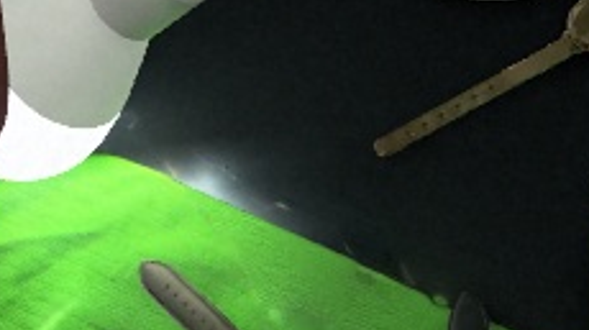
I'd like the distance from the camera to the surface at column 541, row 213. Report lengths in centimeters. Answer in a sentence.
The surface at column 541, row 213 sits 45.2 centimeters from the camera.
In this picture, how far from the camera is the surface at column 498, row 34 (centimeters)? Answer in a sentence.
The surface at column 498, row 34 appears at a camera distance of 49.6 centimeters.
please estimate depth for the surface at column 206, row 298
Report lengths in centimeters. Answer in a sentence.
Along the camera's viewing axis, the surface at column 206, row 298 is 48.4 centimeters out.
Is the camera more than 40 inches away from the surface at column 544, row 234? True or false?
false
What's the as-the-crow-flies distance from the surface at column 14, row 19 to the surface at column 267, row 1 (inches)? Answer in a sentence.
The 3D distance between the surface at column 14, row 19 and the surface at column 267, row 1 comes to 6.6 inches.
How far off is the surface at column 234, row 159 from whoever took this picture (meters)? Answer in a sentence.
The range from the camera to the surface at column 234, row 159 is 0.515 meters.
